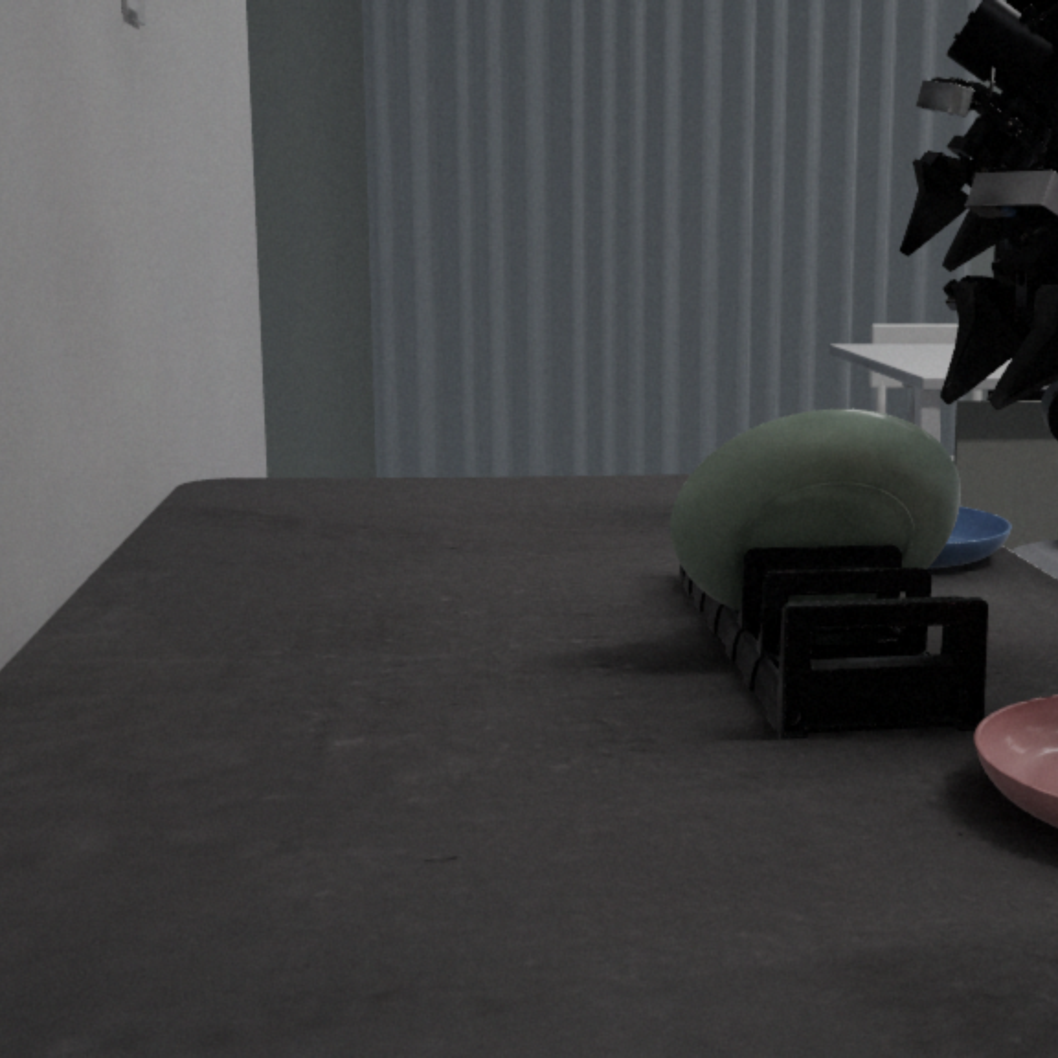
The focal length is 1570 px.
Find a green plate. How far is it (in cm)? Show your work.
Location: (873, 476)
Edge pixels: (670, 534), (956, 469)
Size in pixels = √((956 − 670)² + (534 − 469)²) = 293 px
Physical size ≈ 19.0 cm
Depth = focal length × physical size / size in pixels = 1570 × 19.0 / 293 = 101.8 cm
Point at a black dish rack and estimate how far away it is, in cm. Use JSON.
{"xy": [812, 673], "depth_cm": 89.1}
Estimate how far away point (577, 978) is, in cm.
60.5
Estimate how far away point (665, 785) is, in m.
0.812
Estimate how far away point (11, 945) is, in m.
0.626
